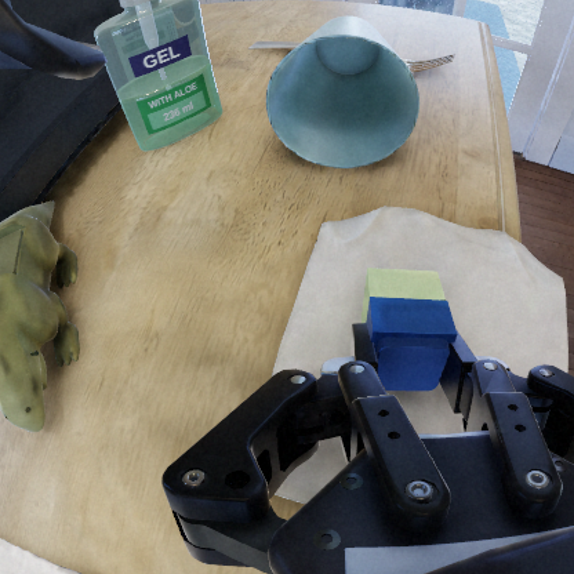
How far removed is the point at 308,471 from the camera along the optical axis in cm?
15.5

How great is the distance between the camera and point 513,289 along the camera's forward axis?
0.187m

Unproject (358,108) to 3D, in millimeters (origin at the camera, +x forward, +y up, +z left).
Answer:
(280, 136, -50)

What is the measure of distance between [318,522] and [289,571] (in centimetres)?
1.3

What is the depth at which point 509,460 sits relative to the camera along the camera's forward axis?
70mm

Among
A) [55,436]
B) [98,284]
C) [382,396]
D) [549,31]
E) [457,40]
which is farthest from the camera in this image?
[549,31]

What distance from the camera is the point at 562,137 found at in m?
1.343

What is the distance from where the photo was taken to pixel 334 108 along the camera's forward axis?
0.283 meters

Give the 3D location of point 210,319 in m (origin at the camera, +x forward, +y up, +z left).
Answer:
(0.203, -0.016, 0.039)

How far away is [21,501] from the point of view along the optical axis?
0.526 feet

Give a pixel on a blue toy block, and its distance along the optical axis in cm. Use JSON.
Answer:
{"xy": [411, 324], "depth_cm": 14.1}

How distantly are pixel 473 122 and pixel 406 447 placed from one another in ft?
0.912

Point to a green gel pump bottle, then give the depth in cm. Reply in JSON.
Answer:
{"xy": [146, 47], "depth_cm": 21.6}

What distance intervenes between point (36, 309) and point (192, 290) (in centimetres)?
8.4

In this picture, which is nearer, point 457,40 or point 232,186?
point 232,186

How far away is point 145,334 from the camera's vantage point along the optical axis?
203mm

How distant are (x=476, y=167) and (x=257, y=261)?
0.159m

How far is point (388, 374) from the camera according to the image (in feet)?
0.481
